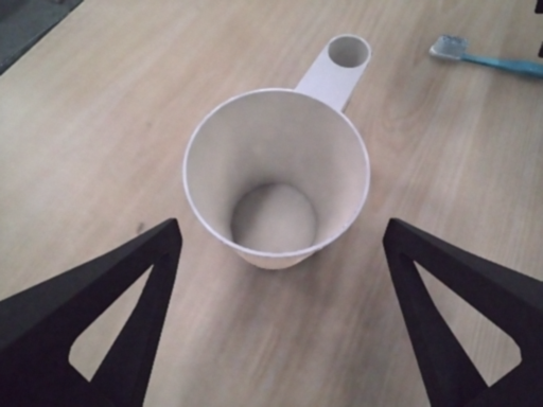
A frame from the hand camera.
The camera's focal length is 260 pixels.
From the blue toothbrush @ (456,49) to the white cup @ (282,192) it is 21.3 cm.
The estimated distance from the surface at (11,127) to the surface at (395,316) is 34.2 cm.
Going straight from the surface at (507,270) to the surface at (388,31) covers 27.9 cm.
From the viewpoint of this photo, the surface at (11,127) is 22.0 cm away.
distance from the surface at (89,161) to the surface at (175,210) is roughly 8.6 cm
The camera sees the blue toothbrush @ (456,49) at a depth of 23.6 cm.
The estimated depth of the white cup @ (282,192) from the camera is 19.9 cm.
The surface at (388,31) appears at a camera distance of 25.9 cm.
